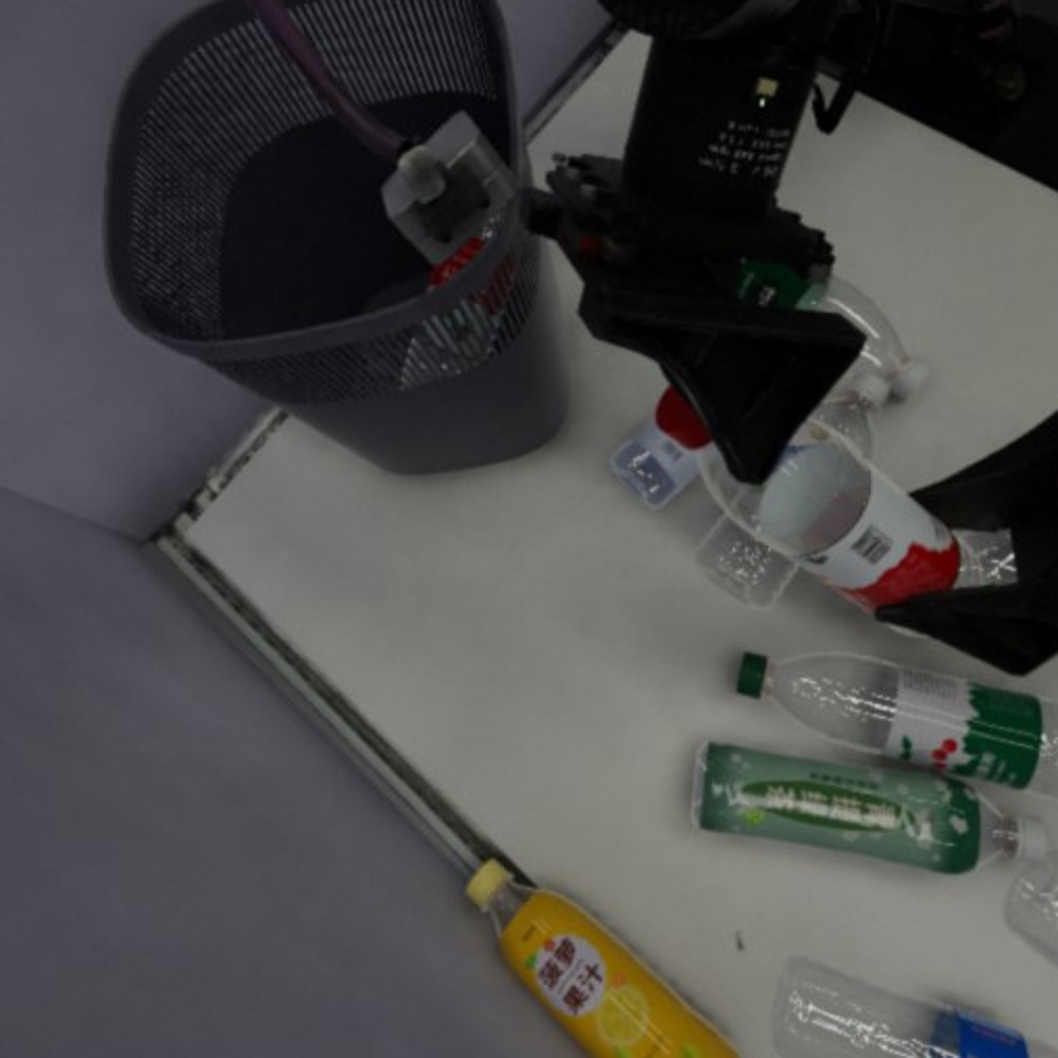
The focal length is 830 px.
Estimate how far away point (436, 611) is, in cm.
69.8
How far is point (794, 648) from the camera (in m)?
0.636
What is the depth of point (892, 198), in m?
0.722
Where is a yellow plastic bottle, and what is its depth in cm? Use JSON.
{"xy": [557, 952], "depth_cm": 55.3}
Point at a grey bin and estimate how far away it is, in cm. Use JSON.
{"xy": [303, 207], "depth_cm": 67.0}
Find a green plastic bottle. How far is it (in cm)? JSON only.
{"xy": [740, 798], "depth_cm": 55.9}
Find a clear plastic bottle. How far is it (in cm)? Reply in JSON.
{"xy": [1021, 746], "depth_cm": 53.2}
